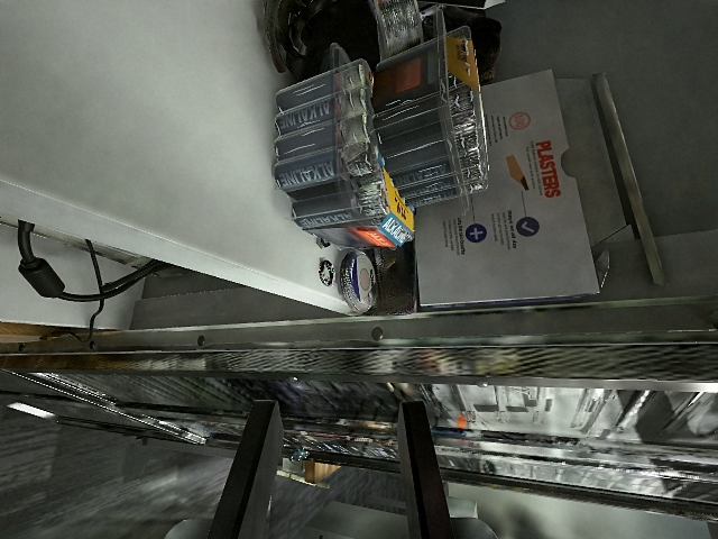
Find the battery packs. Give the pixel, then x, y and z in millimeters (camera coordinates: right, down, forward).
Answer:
[331, 201], at (-12, -30, 132)

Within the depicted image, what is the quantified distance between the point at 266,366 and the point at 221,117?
0.609 feet

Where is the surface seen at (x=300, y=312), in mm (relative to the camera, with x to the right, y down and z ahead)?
(-54, 39, 275)

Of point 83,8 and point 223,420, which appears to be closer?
point 83,8

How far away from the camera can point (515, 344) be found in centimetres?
18.3

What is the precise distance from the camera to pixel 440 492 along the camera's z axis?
0.237 feet

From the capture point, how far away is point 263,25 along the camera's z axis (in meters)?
0.157

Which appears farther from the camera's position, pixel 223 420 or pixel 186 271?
pixel 223 420

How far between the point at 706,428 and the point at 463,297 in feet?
0.677

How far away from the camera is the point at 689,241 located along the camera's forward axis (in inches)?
6.97

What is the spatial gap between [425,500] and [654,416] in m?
0.245

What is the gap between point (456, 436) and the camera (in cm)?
31.3

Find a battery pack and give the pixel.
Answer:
[434,121]

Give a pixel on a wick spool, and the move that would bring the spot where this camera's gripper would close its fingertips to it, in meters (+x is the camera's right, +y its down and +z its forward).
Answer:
(359, 267), offset (0.006, -0.048, 0.104)

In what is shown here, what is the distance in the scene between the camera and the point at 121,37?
0.090 m

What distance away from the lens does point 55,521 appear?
1.043m

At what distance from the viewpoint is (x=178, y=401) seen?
451 millimetres

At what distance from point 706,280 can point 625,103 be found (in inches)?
5.24

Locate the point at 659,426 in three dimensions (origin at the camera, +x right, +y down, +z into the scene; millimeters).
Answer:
(223, 116, 224)

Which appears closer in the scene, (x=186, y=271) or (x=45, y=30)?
(x=45, y=30)
